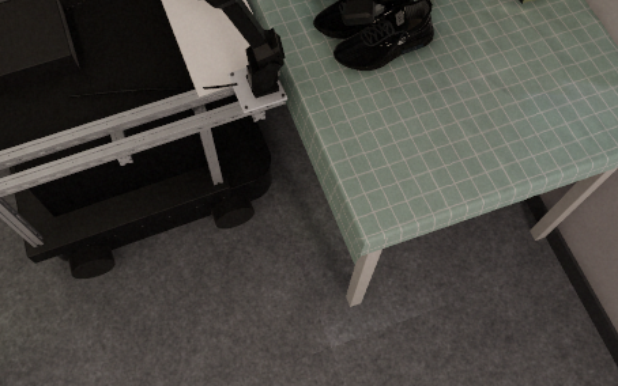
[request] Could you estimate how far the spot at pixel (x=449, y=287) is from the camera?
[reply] Approx. 2.01 meters.
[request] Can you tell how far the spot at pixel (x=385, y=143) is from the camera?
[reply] Approx. 1.37 meters.
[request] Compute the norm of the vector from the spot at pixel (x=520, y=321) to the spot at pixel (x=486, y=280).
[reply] Approx. 0.16 meters.
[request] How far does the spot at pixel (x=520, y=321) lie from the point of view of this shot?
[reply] Approx. 1.96 meters.
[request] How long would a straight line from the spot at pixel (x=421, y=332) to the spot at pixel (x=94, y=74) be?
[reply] Approx. 1.26 meters.
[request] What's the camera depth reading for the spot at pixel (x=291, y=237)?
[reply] Approx. 2.07 meters.
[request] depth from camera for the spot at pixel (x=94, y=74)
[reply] Approx. 1.48 meters.
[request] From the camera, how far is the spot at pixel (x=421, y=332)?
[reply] Approx. 1.94 meters.
